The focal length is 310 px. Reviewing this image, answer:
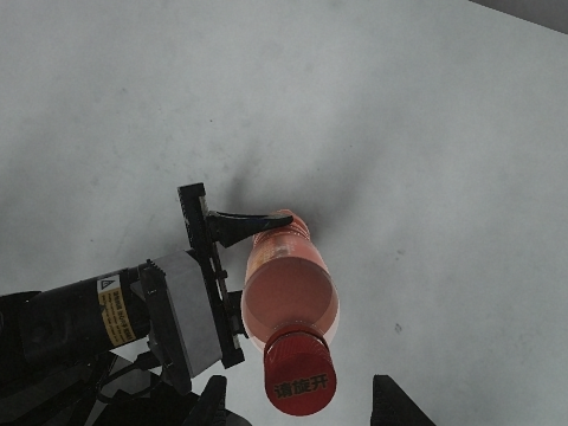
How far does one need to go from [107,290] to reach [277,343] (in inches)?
5.89

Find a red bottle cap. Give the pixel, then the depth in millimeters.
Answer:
(312,383), 128 millimeters

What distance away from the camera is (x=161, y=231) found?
0.378 m

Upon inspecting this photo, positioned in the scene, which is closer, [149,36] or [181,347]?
[181,347]

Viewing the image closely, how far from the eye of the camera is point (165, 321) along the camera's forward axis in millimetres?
168

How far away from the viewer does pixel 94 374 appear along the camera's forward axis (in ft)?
3.057

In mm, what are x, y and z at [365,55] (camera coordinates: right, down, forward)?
(102, -202, 405)

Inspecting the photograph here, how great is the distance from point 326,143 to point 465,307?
0.250 metres

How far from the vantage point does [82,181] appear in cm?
38.7

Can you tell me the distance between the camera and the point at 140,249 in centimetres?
37.6

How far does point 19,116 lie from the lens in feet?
1.305

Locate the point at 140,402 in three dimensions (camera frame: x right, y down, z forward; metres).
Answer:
(-0.417, 0.547, 0.887)

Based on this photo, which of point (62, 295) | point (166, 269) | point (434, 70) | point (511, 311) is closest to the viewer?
point (166, 269)

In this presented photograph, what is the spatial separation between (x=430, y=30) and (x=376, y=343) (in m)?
0.395

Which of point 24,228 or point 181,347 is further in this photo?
point 24,228

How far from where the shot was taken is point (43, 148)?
0.392 meters

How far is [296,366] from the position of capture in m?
0.126

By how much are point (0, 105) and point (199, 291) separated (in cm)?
43.8
